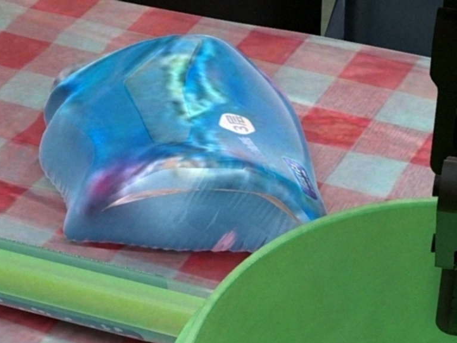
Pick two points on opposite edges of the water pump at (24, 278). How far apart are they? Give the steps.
Real size ≈ 2.7 cm
Edge pixels: (17, 308), (33, 244)
Size in pixels = √((33 - 17)² + (308 - 244)²) = 66 px
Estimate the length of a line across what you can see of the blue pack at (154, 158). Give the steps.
Real size ≈ 11.6 cm
Edge pixels: (55, 188), (298, 117)
Size in pixels = √((298 - 55)² + (188 - 117)²) = 253 px
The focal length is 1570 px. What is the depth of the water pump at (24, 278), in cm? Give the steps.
Depth = focal length × real size / size in pixels = 1570 × 2.7 / 66 = 64.2 cm
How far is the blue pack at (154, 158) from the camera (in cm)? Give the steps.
Depth = focal length × real size / size in pixels = 1570 × 11.6 / 253 = 72.0 cm
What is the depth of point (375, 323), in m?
0.448
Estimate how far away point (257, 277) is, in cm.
41.2
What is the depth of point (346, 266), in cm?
43.0
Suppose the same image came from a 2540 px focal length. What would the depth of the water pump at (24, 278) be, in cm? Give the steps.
Depth = focal length × real size / size in pixels = 2540 × 2.7 / 66 = 103.9 cm
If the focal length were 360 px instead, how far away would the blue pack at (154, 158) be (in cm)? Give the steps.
Depth = focal length × real size / size in pixels = 360 × 11.6 / 253 = 16.5 cm
